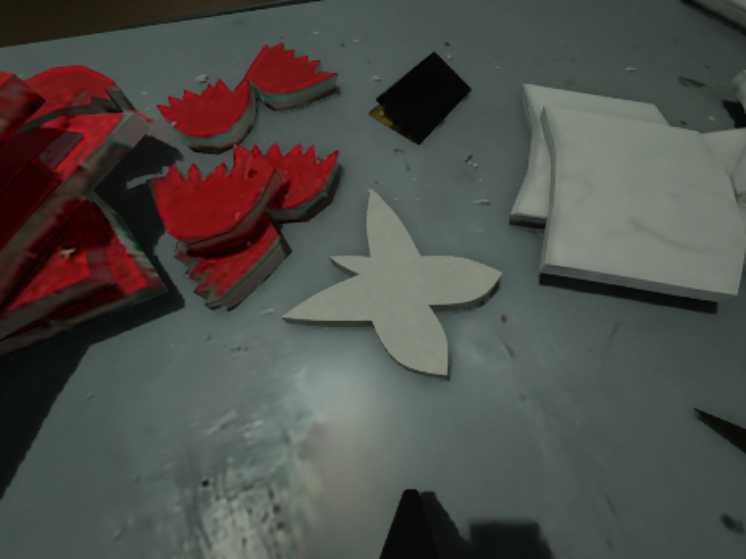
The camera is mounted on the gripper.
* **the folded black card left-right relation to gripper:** right
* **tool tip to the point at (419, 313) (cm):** 7.5
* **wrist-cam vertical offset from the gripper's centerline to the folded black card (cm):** 16.2 up
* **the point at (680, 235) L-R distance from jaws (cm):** 13.2 right
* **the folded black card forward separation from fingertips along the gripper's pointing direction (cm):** 17.8
